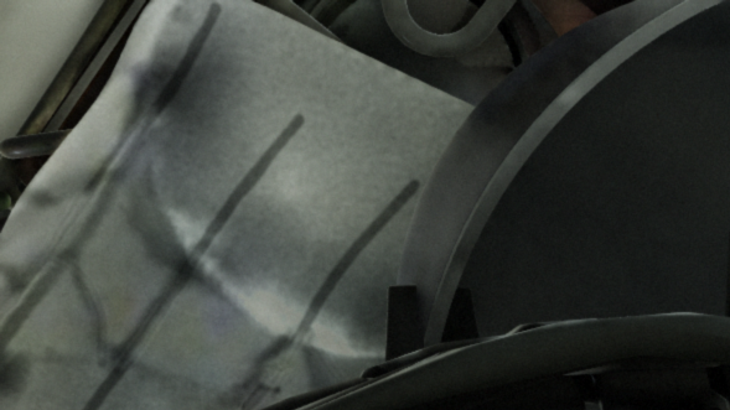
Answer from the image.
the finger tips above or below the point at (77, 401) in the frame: above
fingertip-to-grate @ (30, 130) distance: 7 in
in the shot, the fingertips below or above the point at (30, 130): below
